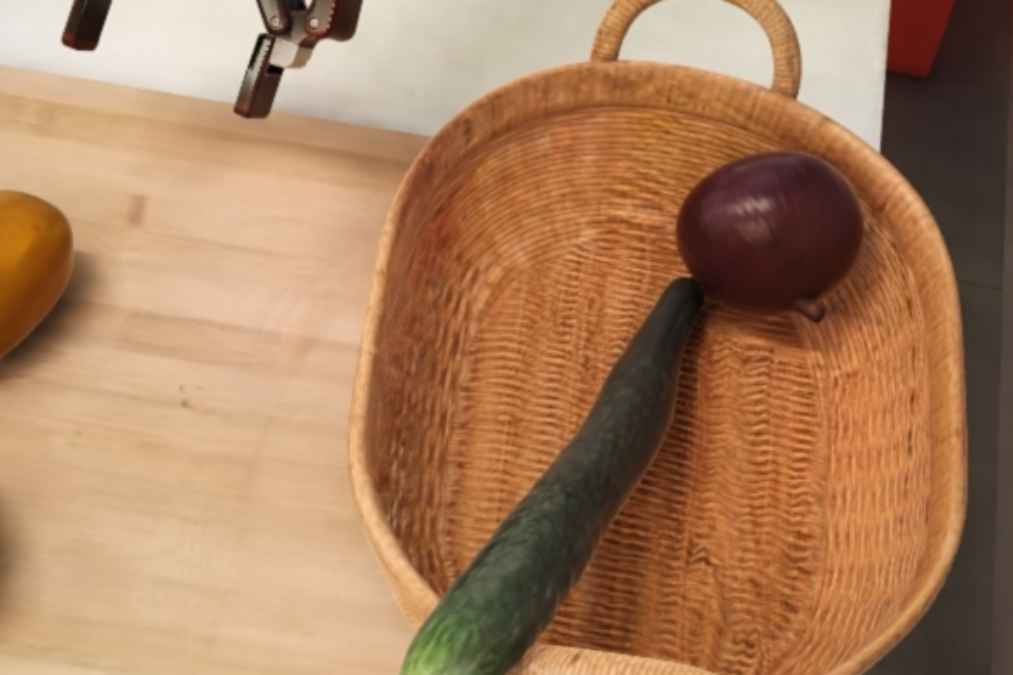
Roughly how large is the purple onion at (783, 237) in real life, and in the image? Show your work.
Physical size ≈ 8.5 cm
Edge pixels: (690, 191), (850, 271)
Size in pixels = √((850 - 690)² + (271 - 191)²) = 179 px
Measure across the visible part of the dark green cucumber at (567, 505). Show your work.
Physical size ≈ 3.7 cm
Edge pixels: (535, 482), (606, 533)
Size in pixels = √((606 - 535)² + (533 - 482)²) = 87 px
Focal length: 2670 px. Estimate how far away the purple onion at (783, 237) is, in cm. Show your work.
Depth = focal length × physical size / size in pixels = 2670 × 8.5 / 179 = 126.8 cm
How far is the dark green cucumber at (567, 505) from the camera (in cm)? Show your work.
Depth = focal length × physical size / size in pixels = 2670 × 3.7 / 87 = 113.6 cm
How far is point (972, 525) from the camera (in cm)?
197.3
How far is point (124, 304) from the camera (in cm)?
124.5
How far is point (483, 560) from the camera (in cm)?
105.6
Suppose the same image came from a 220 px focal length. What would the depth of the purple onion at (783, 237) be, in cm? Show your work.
Depth = focal length × physical size / size in pixels = 220 × 8.5 / 179 = 10.4 cm
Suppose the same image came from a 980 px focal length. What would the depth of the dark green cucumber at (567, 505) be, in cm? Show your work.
Depth = focal length × physical size / size in pixels = 980 × 3.7 / 87 = 41.7 cm
